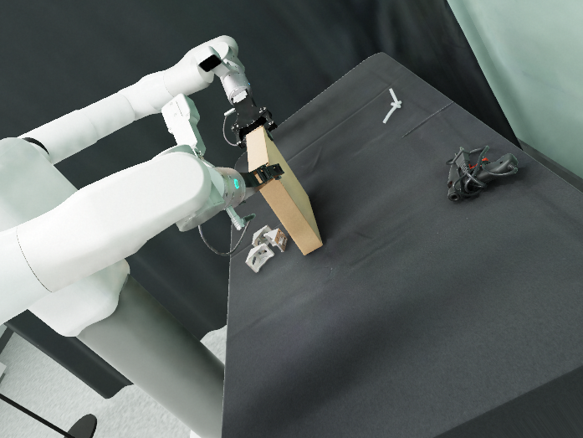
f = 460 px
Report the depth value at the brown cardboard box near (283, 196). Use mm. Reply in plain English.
Seen from the camera, the brown cardboard box near (283, 196) lies at a depth of 812 mm.
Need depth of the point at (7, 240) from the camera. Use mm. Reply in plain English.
The z-distance from the camera to the point at (7, 240) is 435 mm.
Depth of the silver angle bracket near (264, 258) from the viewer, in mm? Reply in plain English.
The scene depth at the silver angle bracket near (264, 258) is 970 mm.
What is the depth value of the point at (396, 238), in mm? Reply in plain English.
Along the camera's viewing axis, the point at (396, 238) is 758 mm out.
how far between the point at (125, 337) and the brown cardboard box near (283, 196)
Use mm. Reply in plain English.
As the crow flies, the point at (125, 337) to the brown cardboard box near (283, 196) is 472 mm.
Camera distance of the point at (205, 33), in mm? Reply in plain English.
In camera coordinates, the point at (205, 33) has a depth of 1595 mm.
